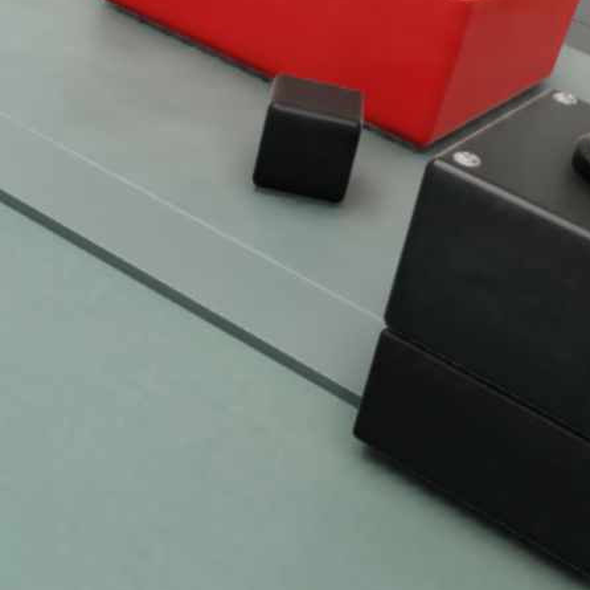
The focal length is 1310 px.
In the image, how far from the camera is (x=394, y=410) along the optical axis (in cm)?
30.7

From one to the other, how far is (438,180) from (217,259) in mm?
111

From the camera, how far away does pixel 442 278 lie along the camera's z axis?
28.6cm

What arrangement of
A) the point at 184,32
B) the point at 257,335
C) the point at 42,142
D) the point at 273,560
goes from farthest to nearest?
the point at 184,32
the point at 42,142
the point at 257,335
the point at 273,560

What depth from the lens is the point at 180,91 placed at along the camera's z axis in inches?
18.21

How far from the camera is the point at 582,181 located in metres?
0.282

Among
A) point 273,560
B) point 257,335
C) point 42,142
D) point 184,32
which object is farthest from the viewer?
point 184,32

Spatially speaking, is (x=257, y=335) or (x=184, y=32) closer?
(x=257, y=335)

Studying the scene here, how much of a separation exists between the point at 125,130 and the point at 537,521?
0.202 meters

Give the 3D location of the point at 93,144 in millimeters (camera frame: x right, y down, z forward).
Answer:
(-64, -48, 416)

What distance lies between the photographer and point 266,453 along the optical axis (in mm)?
314

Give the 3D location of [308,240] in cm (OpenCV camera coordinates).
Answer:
(0.4, -1.7, 39.3)

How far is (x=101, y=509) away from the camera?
0.288 metres

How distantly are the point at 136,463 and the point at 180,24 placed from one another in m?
0.240

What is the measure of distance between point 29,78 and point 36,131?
3.9cm

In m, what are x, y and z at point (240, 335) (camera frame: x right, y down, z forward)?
(-0.015, 0.010, 0.350)

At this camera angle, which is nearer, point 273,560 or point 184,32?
point 273,560

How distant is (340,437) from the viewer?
0.325 metres

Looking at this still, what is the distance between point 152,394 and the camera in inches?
12.75

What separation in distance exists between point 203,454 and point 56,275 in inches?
3.06

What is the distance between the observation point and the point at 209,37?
1.609 feet

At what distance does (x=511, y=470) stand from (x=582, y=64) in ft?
1.053
